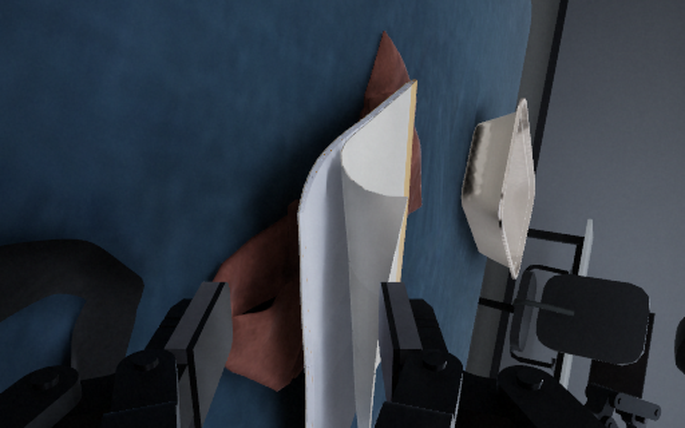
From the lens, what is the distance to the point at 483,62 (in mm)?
543

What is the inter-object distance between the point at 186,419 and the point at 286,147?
0.501ft

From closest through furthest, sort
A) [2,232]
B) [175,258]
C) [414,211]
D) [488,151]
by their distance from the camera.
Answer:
[2,232] → [175,258] → [414,211] → [488,151]

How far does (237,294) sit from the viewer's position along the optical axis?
0.232 meters

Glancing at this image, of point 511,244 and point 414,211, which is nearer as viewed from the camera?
point 414,211

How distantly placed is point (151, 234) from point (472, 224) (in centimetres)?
43.2

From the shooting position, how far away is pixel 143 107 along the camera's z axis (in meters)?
0.177

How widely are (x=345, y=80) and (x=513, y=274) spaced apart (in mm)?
399

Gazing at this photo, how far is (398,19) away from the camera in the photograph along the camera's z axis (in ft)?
1.130

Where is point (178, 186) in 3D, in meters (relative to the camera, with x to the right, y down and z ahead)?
(-0.059, -0.010, 0.196)

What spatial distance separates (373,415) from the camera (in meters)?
0.413

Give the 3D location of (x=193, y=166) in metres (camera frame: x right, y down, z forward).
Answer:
(-0.055, -0.018, 0.201)

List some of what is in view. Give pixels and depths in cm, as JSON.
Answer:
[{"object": "white paper", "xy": [336, 221], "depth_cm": 25.2}, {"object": "beige container", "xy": [499, 169], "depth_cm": 51.4}]

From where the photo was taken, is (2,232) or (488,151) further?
(488,151)

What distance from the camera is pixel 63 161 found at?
15.5 centimetres

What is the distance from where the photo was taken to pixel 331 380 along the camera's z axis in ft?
0.931

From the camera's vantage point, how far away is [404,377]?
0.111m

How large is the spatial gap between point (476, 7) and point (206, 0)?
36.2 cm
